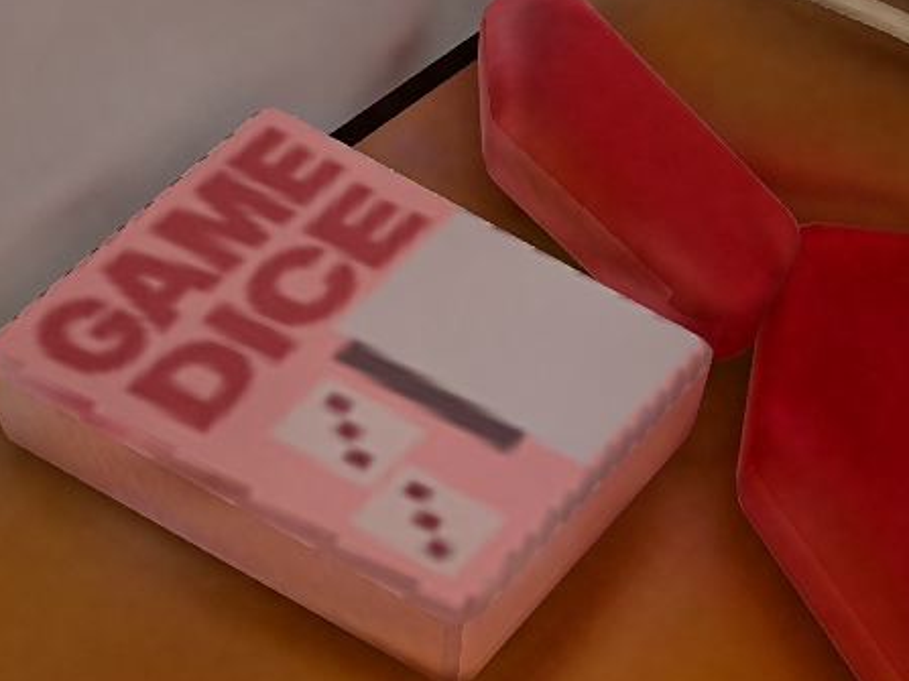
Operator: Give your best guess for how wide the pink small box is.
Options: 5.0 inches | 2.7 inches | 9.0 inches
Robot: 2.7 inches
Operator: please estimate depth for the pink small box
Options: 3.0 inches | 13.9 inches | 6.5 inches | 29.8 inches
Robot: 6.5 inches
